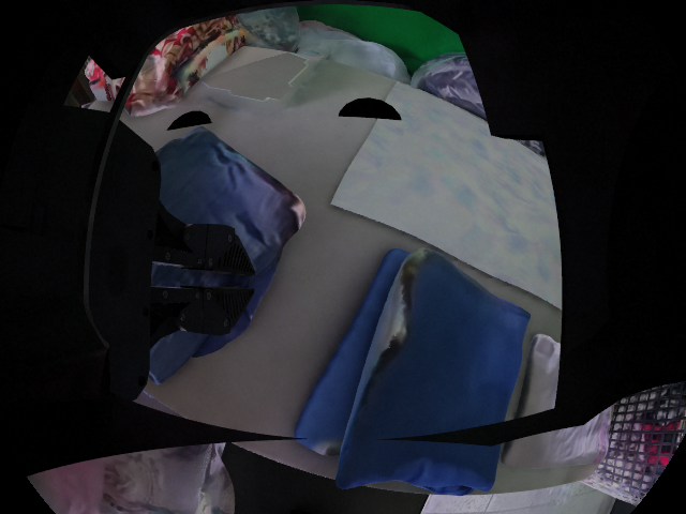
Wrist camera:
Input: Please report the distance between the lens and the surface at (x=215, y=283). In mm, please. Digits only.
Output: 189
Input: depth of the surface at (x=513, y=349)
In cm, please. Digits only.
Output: 23.5
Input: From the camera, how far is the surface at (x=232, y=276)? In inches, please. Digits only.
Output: 7.5
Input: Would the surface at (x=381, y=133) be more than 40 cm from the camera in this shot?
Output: nope
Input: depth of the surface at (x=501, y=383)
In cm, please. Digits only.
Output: 22.0
